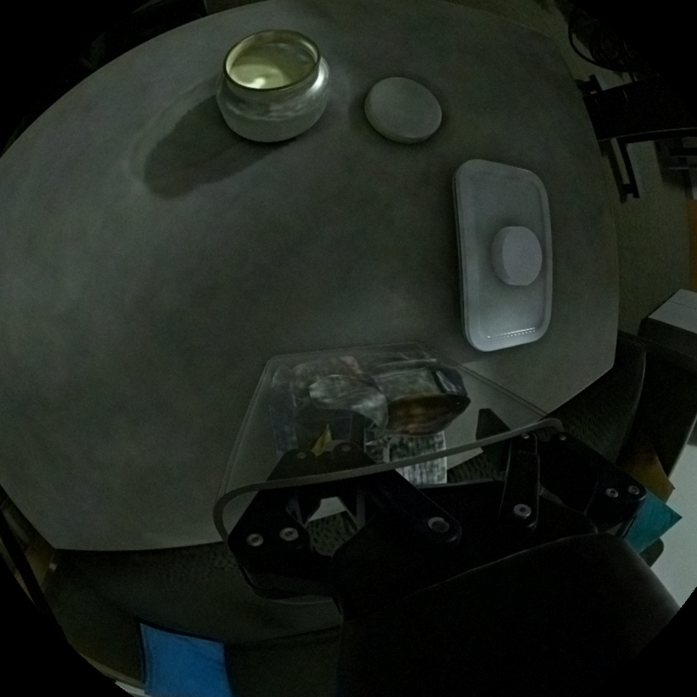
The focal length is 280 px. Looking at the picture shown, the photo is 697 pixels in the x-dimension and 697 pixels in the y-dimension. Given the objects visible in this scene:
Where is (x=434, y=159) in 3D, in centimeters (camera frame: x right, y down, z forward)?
(7.1, -16.1, 19.5)

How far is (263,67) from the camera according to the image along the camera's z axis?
0.370ft

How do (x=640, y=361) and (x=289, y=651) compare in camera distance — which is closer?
(x=640, y=361)

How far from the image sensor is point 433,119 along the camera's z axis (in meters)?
0.171

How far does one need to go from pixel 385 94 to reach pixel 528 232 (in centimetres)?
16.2

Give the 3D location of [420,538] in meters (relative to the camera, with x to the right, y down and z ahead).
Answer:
(0.018, 0.048, 0.059)

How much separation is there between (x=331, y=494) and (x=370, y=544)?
4.9 cm

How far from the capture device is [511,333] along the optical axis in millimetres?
222

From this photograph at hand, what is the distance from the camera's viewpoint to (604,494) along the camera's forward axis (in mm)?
57

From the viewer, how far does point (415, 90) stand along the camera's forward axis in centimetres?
16.0

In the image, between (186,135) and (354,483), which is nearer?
(354,483)

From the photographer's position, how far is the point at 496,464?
0.122 m

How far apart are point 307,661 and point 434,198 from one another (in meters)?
1.026

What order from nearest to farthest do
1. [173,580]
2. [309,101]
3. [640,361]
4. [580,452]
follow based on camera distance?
[580,452]
[309,101]
[173,580]
[640,361]

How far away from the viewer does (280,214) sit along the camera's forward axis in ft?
0.623

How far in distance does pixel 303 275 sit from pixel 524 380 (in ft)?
0.874

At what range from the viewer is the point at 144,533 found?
25.0cm
